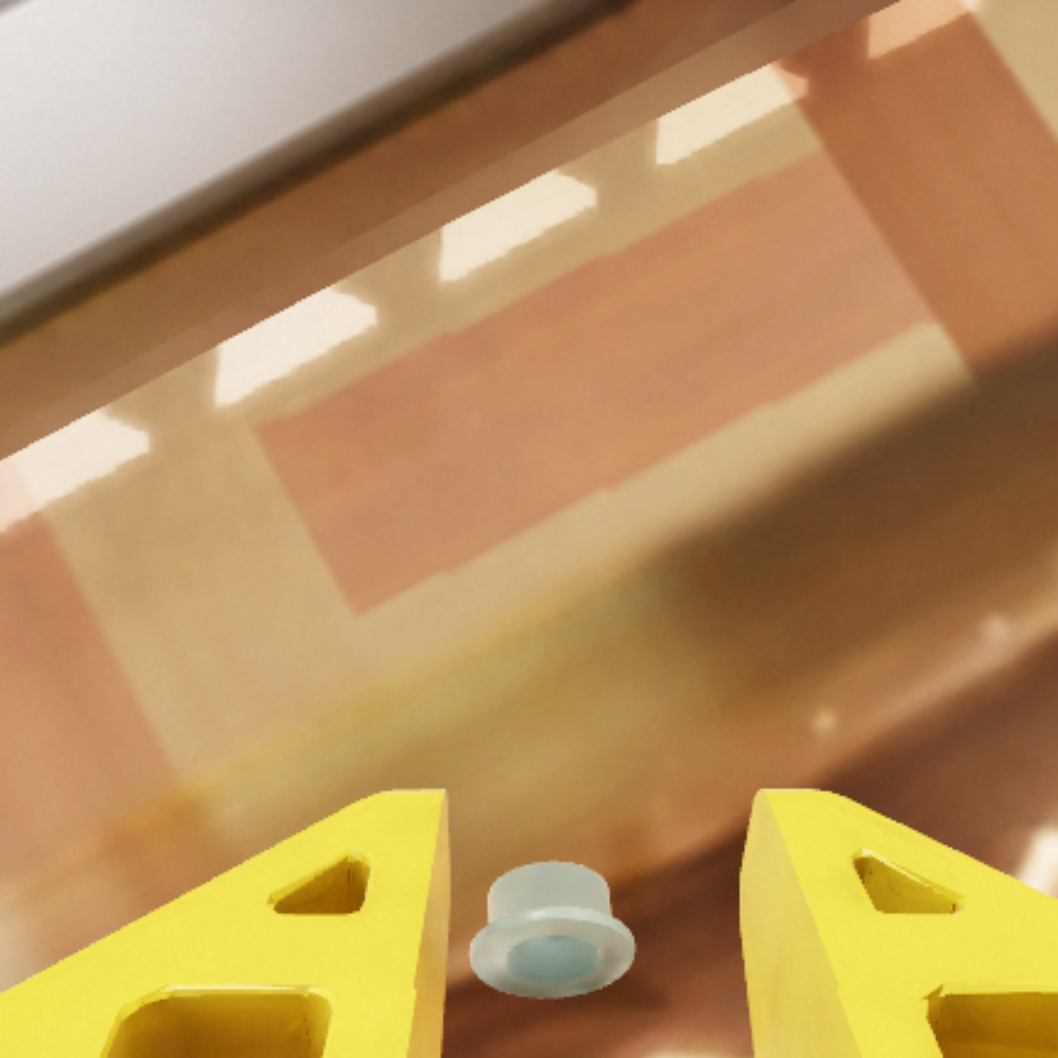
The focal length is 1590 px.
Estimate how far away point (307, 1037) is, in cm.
8.6
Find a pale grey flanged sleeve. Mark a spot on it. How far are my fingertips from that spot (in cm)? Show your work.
Where the fingertips would meet: at (598, 836), depth ≈ 10.7 cm
Pale grey flanged sleeve: at (542, 912), depth ≈ 12.0 cm
Forward = object depth - fingertip depth = 12.0 - 10.7 = 1.3 cm
Right of the fingertips ≈ -0.4 cm
Down from the fingertips ≈ 0.8 cm
Total distance = sqrt(forward^2 + right^2 + down^2) = sqrt(1.3^2 + (-0.4)^2 + 0.8^2) = 1.6 cm
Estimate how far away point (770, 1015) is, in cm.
10.2
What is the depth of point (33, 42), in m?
0.079
